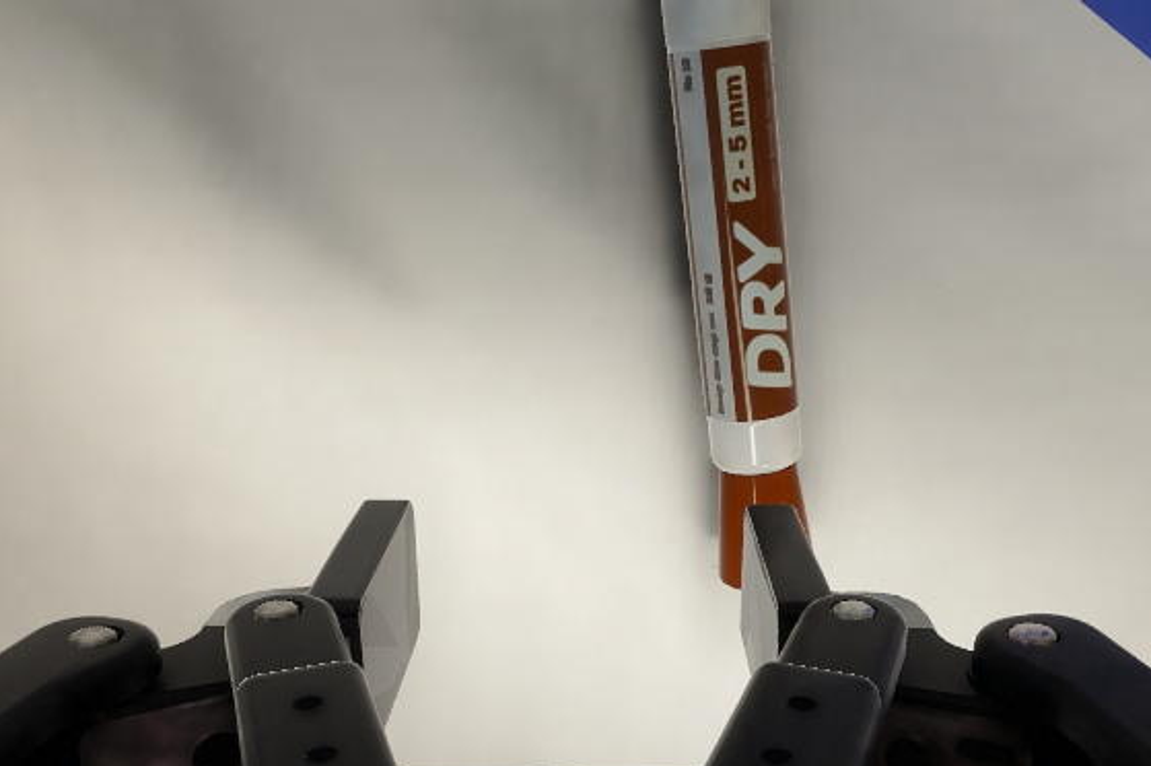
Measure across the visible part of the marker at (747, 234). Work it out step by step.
Physical size ~ 1.7 cm
Edges: (687, 239), (786, 231)
Apparent size = sqrt((786 - 687)**2 + (239 - 231)**2) = 99 px
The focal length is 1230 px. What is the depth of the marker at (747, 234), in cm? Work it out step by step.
Depth = focal length * physical size / apparent size = 1230 * 1.7 / 99 = 21.1 cm
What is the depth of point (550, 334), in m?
0.236
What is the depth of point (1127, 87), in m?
0.219
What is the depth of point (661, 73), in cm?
21.8
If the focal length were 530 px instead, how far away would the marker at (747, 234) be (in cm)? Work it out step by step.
Depth = focal length * physical size / apparent size = 530 * 1.7 / 99 = 9.1 cm
